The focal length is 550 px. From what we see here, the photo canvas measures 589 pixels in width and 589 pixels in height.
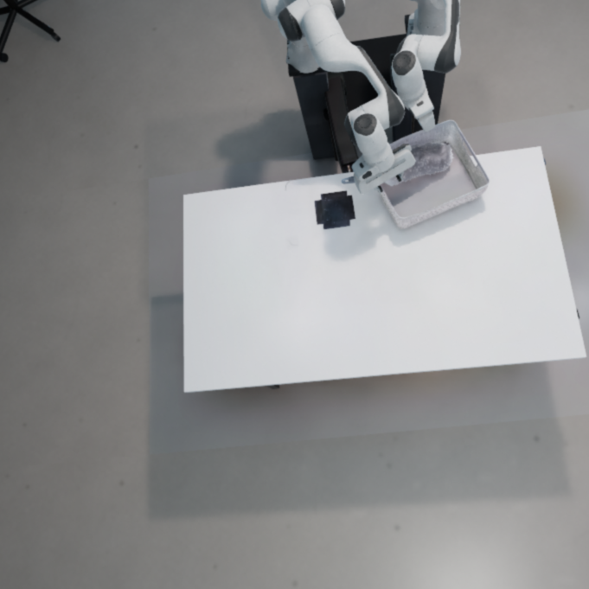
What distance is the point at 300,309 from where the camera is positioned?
1.951 metres

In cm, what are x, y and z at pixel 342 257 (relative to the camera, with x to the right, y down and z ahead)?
(17.3, -13.5, 197.8)

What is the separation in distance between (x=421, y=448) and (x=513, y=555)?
0.557 metres

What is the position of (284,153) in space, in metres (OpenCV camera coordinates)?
(-0.057, -0.775, 2.992)

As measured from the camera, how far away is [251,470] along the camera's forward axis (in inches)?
101.15

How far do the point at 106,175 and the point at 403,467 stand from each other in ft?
7.387

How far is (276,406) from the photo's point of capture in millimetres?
2630

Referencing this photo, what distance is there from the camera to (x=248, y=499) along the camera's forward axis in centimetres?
253.6

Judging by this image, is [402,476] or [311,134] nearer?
[402,476]

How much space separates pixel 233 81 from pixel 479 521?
103.45 inches

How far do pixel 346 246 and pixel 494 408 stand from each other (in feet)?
3.630

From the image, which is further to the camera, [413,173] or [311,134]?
[311,134]

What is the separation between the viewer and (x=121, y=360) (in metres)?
2.820

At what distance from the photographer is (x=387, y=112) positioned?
5.294 feet

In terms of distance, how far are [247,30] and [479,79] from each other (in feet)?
4.546

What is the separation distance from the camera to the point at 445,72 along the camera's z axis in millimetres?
1621

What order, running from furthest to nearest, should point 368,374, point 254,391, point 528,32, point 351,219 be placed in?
point 528,32 > point 254,391 > point 351,219 > point 368,374

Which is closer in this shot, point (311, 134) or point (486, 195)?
point (486, 195)

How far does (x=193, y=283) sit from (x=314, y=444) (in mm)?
1015

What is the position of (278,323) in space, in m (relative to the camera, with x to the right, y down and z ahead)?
(-0.059, 0.102, 1.951)

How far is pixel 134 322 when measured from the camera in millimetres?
2865

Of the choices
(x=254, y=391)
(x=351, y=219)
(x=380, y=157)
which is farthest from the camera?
(x=254, y=391)

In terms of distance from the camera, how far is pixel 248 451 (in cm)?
259.4
